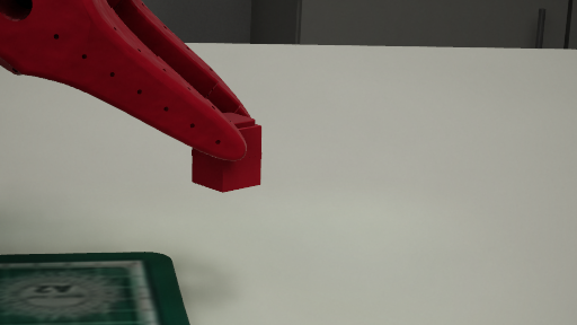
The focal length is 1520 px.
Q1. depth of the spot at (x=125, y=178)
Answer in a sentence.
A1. It's roughly 61.9 centimetres from the lens.

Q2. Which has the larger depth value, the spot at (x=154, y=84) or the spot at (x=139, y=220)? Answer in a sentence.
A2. I think the spot at (x=139, y=220).

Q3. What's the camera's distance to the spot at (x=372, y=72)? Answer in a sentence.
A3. It's about 84.0 centimetres away.

